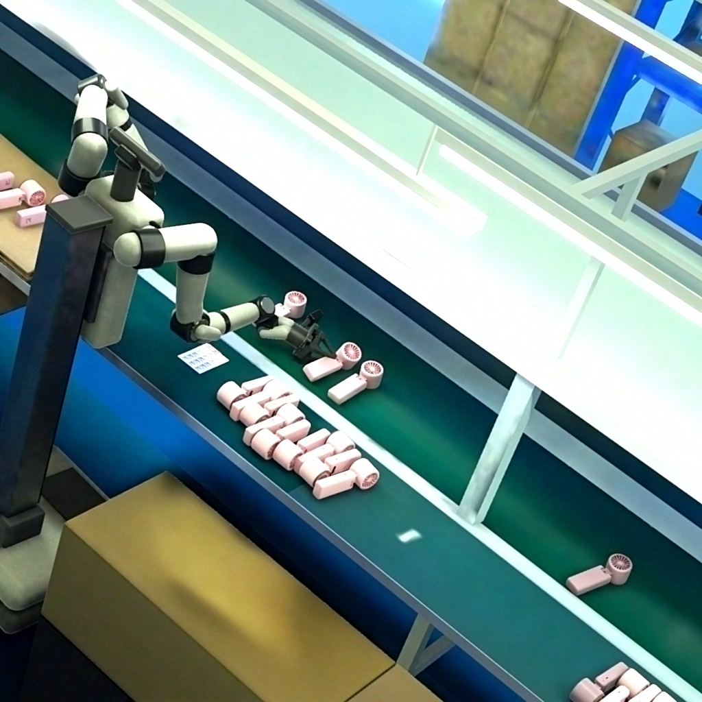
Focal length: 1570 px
Find which of the spot at <445, 453> and the spot at <287, 665> lies farther from the camera. -> The spot at <445, 453>.
What distance separates the white belt side rail located at <650, 660> from the camera? Give it in m. A rough figure will do. -> 3.7 m.
In this image, is the pink fan located at <317, 370> over 2 m away from the camera? -> Yes.
Compute the depth of the piled fan located at <315, 472> in camera coordinates. Give it in m. A rough figure will do. -> 3.8 m.
Is the spot at <99, 458> less than 3 m from the camera? -> No.
Checking: how far is the spot at <121, 108> from my camera right now? Give it in m. A rough figure will do. -> 4.1 m.
Is the spot at <339, 511> nearer than 9 m to the camera or not? -> Yes.
Please report the distance between the lens and the spot at <677, 147>. Give it in m. A rough figure will do. -> 3.5 m.
